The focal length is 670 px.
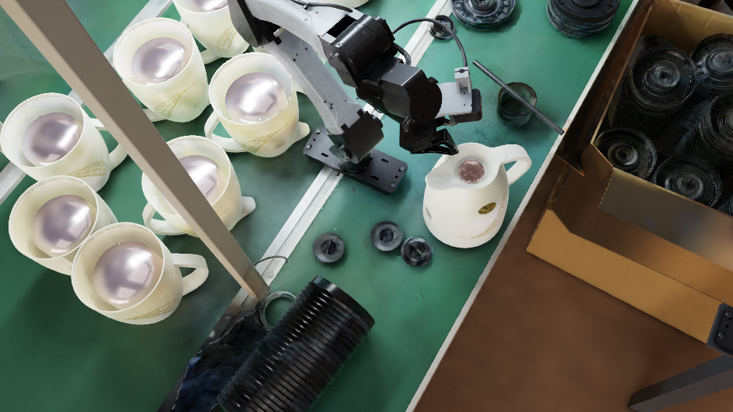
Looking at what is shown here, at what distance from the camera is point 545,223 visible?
69.45 inches

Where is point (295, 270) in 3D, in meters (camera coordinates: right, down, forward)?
(-0.131, 0.119, 1.236)

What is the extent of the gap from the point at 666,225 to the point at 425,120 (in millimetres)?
704

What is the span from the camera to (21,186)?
4.401ft

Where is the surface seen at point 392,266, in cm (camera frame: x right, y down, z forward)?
(4.8, 11.1, 122.9)

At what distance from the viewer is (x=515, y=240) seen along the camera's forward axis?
2.00 metres

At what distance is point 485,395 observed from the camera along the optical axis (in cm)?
183.5

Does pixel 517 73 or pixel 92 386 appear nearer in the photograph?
pixel 92 386

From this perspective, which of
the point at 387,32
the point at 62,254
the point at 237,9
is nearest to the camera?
the point at 387,32

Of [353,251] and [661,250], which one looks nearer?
[353,251]

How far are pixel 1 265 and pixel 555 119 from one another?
1.11 m

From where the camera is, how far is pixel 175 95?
1.24 m

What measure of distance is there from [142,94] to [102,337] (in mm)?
449

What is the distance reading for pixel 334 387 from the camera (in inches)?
45.31

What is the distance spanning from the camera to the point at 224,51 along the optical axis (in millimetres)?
1379

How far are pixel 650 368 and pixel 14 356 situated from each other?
1.56m

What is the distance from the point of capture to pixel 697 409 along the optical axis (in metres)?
1.79
